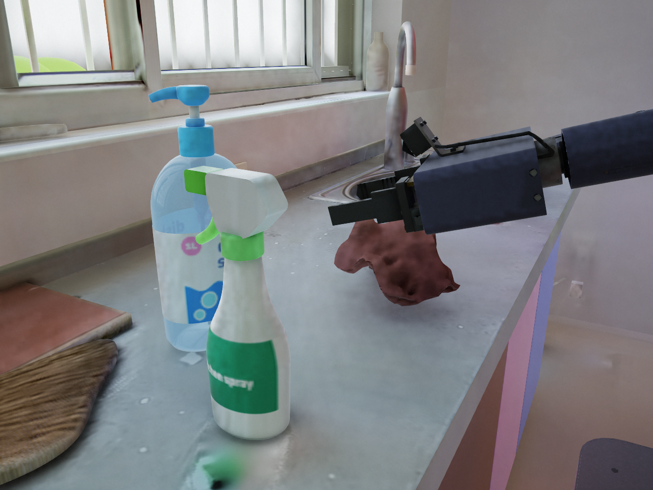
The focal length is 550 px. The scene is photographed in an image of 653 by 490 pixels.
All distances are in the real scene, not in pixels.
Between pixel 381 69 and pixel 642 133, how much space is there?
4.915ft

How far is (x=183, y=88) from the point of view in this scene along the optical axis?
530 millimetres

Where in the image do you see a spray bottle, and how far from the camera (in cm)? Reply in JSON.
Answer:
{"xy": [258, 368], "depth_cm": 43.0}

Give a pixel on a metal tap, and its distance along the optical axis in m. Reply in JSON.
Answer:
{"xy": [392, 145], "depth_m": 1.484}

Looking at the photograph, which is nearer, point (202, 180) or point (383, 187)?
point (202, 180)

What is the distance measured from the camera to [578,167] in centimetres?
39.8

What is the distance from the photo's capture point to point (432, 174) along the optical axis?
38.3cm

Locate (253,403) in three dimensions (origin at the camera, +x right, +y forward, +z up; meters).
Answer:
(-0.058, 0.441, -0.127)

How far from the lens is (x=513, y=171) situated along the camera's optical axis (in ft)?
1.192

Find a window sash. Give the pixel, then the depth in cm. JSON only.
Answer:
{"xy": [221, 83], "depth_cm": 122.8}

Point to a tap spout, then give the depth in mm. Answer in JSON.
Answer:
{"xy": [407, 35], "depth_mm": 1275}

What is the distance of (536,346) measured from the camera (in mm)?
1460

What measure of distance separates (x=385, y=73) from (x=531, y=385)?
106.2 cm

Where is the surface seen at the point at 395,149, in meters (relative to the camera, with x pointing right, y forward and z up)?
(0.187, 1.485, 0.257)

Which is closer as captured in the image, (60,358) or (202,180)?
(202,180)

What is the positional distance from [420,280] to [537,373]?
3.886 feet

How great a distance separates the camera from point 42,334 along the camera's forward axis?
597 millimetres

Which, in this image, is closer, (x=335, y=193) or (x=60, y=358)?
(x=60, y=358)

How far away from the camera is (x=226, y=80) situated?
124.0 centimetres

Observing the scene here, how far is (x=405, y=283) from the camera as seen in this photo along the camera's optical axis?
670 millimetres

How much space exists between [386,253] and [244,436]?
0.311m
